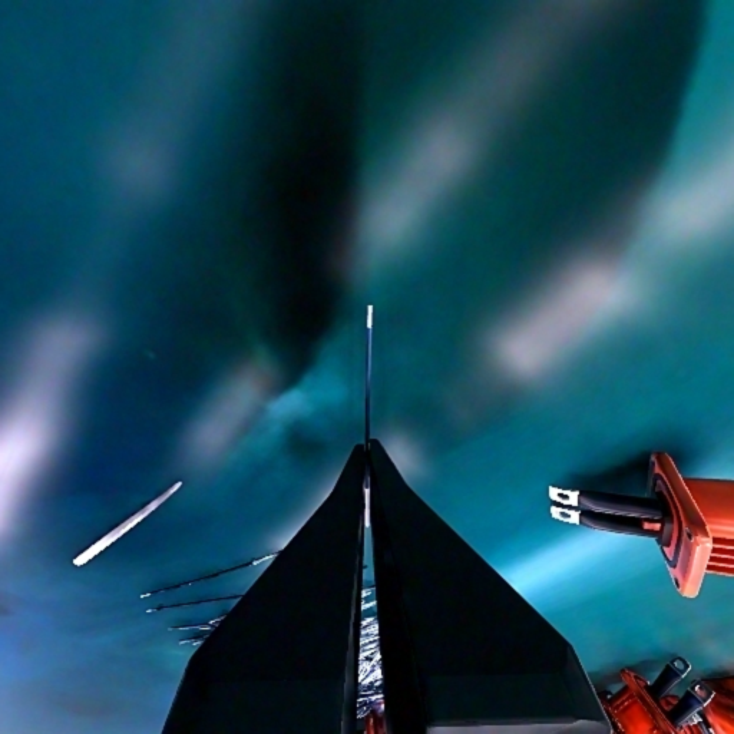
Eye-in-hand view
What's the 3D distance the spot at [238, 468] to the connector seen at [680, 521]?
approx. 0.161 meters
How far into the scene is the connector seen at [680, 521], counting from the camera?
approx. 0.103 meters
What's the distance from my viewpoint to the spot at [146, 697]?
approx. 0.232 meters
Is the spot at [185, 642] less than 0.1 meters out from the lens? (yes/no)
no
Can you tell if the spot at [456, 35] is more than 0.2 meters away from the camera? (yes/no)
no
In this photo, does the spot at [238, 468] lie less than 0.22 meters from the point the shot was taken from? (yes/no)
yes
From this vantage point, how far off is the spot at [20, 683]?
approx. 0.216 meters
